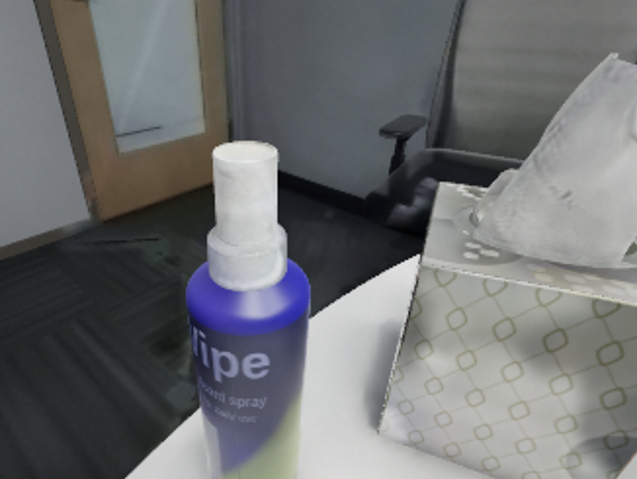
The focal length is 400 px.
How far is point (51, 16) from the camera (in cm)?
157.5
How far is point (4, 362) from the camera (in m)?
1.259
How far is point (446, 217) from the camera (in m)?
0.225
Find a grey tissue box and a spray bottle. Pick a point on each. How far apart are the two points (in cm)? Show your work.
Grey tissue box: at (530, 378), depth ≈ 19.0 cm
Spray bottle: at (258, 476), depth ≈ 18.9 cm
Offset across the image ≈ 13.6 cm
Depth offset = 19.0 − 18.9 = 0.1 cm
Total distance = √(offset across the image² + depth offset²) = √(13.6² + 0.1²) = 13.6 cm
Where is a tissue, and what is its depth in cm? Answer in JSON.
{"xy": [569, 200], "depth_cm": 17.2}
